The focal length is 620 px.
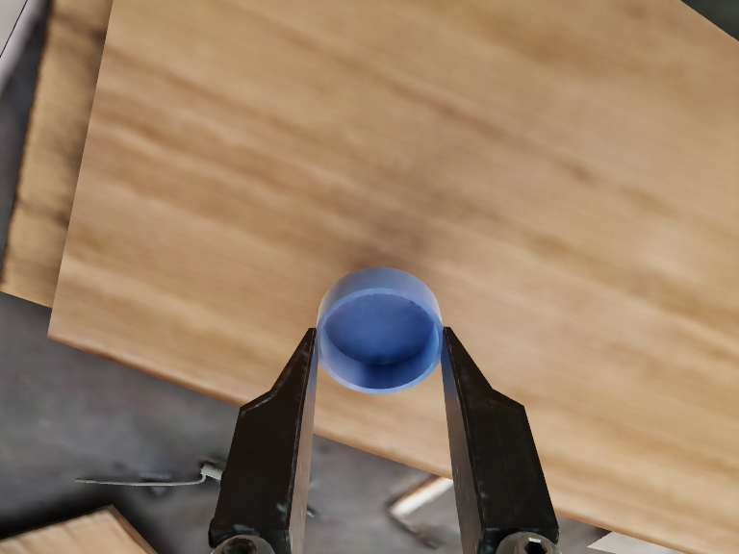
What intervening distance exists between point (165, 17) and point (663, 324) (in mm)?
160

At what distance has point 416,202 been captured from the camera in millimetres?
165

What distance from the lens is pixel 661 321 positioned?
18.4cm

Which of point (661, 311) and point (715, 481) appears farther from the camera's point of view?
point (715, 481)

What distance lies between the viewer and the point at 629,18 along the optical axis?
142 millimetres

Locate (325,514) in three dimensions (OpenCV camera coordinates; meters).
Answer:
(-0.020, 0.107, 0.278)

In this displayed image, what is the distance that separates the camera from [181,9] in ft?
0.464

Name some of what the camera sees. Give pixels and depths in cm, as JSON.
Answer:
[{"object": "blue cap", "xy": [367, 342], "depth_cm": 15.8}]

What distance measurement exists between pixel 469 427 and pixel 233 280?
0.092 meters

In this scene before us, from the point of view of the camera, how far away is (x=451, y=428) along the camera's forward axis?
0.128 meters

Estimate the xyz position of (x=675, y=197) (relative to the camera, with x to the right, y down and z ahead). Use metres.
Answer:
(0.081, -0.021, 0.164)

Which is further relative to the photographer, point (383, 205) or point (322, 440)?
point (322, 440)

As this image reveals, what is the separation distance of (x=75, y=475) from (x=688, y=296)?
0.817 ft

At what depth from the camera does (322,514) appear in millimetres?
278

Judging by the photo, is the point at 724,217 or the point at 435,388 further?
the point at 435,388

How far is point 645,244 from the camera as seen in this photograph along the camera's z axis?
0.562 feet

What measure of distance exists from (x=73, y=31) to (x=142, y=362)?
9.7 centimetres

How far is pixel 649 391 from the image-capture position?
0.198m
